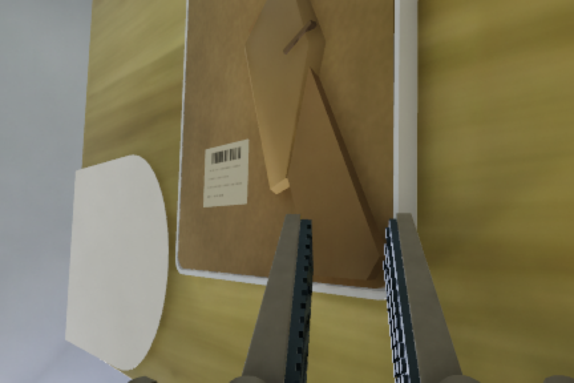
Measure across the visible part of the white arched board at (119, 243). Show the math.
Actual size: about 14.9 cm
Endpoints: (112, 365), (125, 157)
Apparent size = sqrt((125 - 112)^2 + (365 - 157)^2) = 208 px
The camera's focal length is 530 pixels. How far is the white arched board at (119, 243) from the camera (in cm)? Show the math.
Depth = focal length * actual size / apparent size = 530 * 14.9 / 208 = 38.0 cm
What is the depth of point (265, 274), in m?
0.229
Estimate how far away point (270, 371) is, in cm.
10.6
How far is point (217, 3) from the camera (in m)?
0.280
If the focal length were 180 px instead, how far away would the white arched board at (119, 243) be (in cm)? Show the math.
Depth = focal length * actual size / apparent size = 180 * 14.9 / 208 = 12.9 cm
